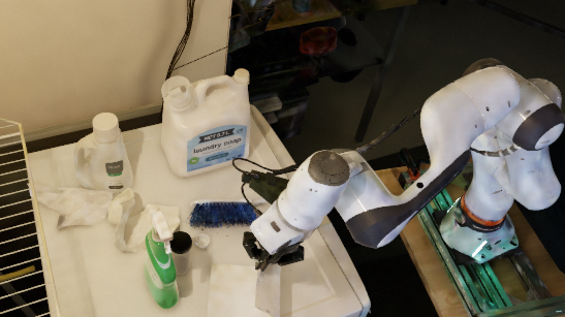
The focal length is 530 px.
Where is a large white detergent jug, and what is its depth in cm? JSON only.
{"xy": [213, 134], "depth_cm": 133.6}
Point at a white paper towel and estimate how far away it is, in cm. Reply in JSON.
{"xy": [230, 284], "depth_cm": 120.4}
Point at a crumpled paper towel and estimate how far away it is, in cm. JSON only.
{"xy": [69, 203], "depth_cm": 128.9}
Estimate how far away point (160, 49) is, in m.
1.514
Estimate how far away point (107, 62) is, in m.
1.472
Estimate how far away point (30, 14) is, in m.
1.286
